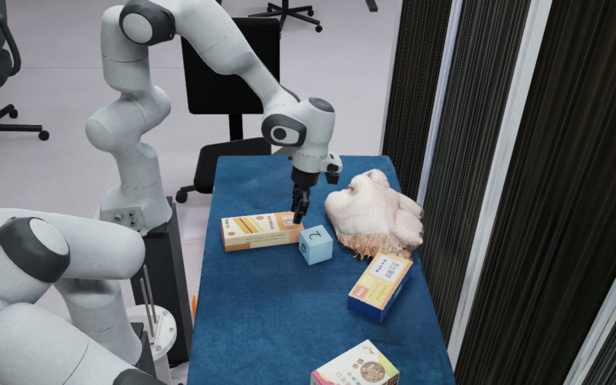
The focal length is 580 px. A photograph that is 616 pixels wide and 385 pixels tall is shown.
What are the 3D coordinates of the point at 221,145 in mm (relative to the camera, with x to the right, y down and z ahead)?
(-377, -202, 2524)

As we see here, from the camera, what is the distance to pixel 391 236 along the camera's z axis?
5.183ft

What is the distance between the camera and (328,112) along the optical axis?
1.405m

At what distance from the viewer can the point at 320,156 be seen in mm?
1461

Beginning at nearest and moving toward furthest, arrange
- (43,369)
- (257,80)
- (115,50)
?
1. (43,369)
2. (115,50)
3. (257,80)

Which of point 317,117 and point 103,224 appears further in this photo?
point 317,117

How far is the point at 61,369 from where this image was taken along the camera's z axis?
2.420ft

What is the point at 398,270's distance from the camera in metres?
1.519

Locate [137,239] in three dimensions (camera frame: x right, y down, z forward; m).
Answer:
(-0.325, 0.090, 1.110)

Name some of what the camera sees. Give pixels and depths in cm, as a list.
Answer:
- egg roll box (274,234): 162.9 cm
- light blue number cube (311,239): 157.4 cm

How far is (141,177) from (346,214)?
579 millimetres

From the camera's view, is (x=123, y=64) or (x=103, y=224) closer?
(x=103, y=224)

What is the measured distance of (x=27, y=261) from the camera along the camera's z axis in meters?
0.762

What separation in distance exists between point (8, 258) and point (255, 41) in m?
1.749

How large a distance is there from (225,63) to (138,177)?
1.509ft

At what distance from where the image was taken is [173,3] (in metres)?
1.283

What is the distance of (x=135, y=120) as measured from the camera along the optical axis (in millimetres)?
1485

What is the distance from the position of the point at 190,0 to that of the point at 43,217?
58.2 centimetres
